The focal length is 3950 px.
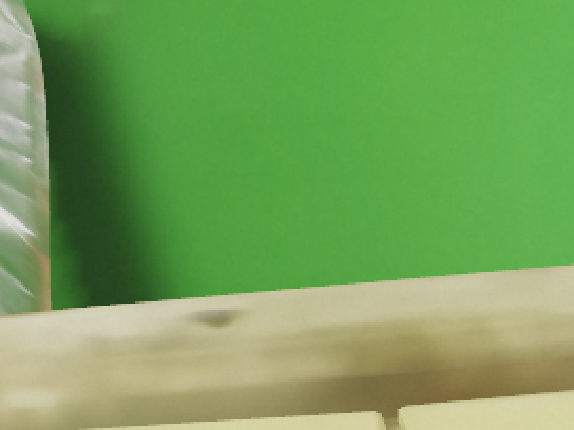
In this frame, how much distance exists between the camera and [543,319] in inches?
21.75

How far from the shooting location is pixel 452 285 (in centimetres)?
56.5

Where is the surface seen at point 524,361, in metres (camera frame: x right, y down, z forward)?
(0.033, 0.020, 0.549)

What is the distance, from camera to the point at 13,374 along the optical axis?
0.55 m

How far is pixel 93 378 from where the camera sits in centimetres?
54.5

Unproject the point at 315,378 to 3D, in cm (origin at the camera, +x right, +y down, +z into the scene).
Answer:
(0.4, 2.3, 54.6)

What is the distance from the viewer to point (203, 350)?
54.8 cm

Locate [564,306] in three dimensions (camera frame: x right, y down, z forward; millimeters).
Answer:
(39, 13, 556)

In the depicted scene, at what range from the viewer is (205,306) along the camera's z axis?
0.56 meters

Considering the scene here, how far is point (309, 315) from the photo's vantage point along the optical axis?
556mm

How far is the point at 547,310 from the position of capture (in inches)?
21.84

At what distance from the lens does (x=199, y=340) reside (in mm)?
551
